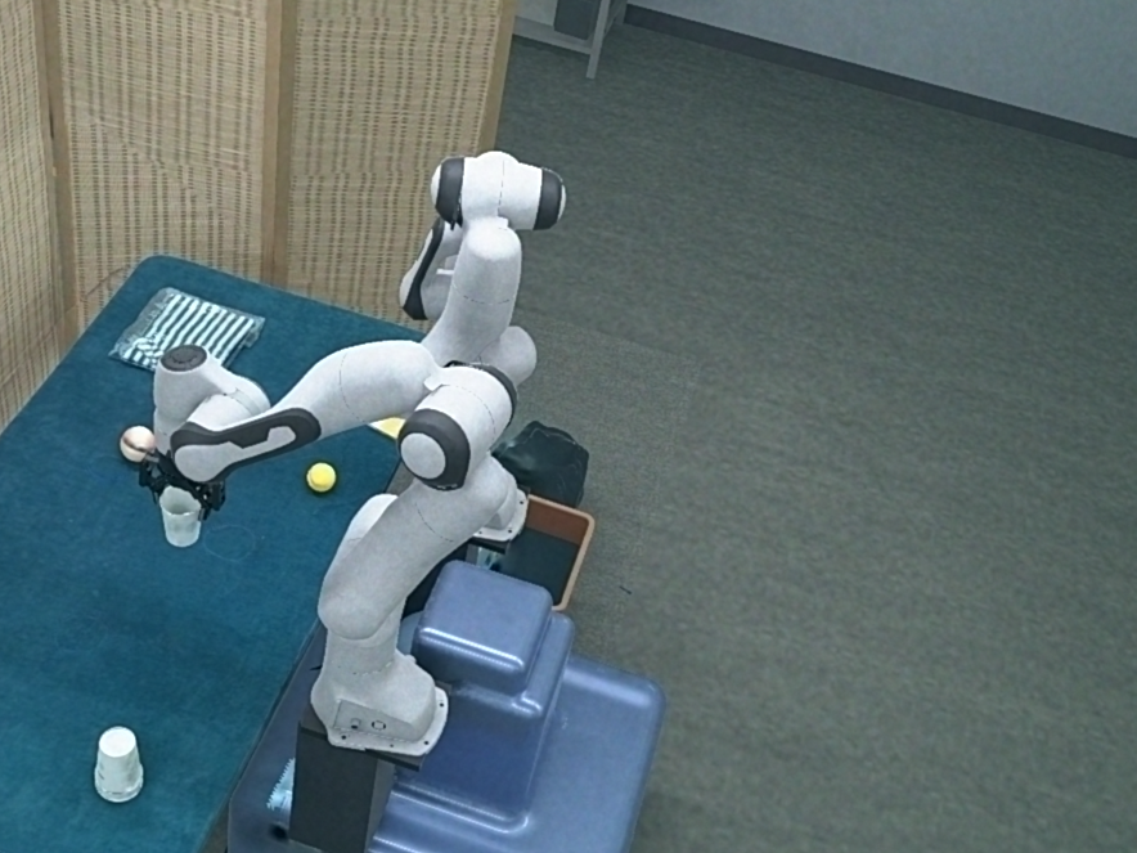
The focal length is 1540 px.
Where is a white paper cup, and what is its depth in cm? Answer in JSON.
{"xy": [122, 768], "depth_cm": 230.2}
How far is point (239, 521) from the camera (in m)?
2.800
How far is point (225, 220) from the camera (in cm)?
348.5
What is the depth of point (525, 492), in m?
2.931
